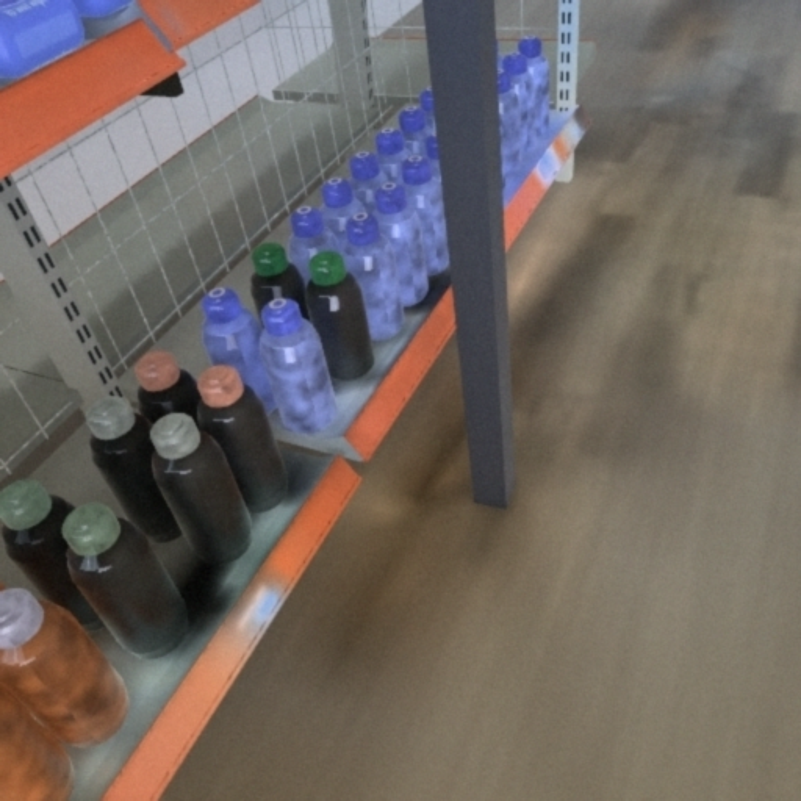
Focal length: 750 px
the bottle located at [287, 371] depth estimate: 31 in.
